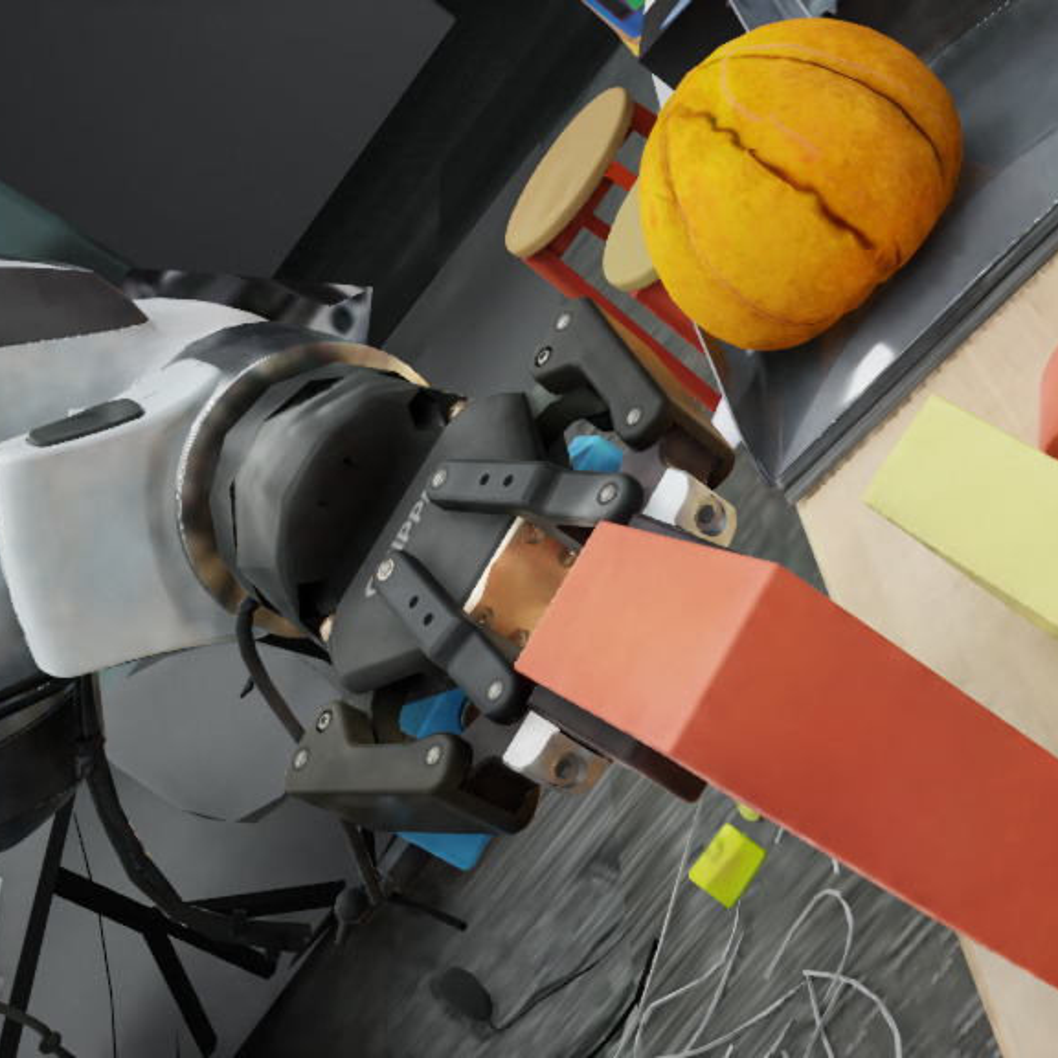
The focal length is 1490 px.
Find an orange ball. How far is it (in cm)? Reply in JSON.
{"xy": [731, 202], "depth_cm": 56.9}
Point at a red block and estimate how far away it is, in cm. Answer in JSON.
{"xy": [899, 765], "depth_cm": 25.8}
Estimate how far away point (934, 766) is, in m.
0.261
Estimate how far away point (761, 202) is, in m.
0.565
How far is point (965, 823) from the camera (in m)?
0.265
